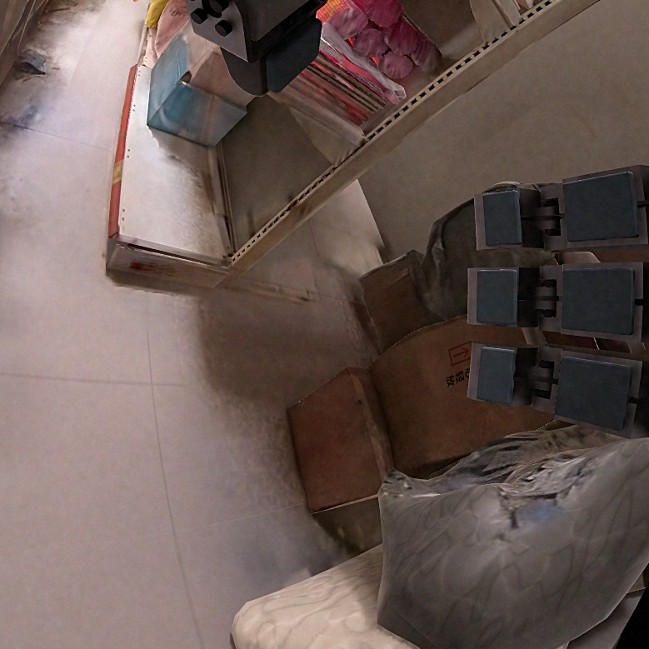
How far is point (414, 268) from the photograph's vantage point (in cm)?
159.8

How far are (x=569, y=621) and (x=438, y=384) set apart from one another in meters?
0.622

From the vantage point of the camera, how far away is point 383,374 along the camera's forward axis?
105.9 centimetres

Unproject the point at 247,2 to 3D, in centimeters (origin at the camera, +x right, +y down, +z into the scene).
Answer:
(-1.5, -6.7, 6.2)

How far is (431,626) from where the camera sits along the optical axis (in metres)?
0.414

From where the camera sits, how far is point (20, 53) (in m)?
0.911

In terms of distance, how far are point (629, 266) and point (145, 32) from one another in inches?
80.51

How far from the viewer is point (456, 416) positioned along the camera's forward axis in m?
0.871

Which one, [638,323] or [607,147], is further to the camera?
[607,147]

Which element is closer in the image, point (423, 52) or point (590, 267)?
point (590, 267)

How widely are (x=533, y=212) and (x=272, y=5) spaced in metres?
0.125

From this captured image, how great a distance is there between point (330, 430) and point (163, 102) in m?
1.116

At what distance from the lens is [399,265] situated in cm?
165.2

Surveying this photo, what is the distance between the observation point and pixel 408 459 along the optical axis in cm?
93.6

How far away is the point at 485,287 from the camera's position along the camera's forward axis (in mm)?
155

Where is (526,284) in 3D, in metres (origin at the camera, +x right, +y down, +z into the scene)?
(0.082, -0.016, 0.147)

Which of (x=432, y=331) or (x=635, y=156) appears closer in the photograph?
(x=432, y=331)
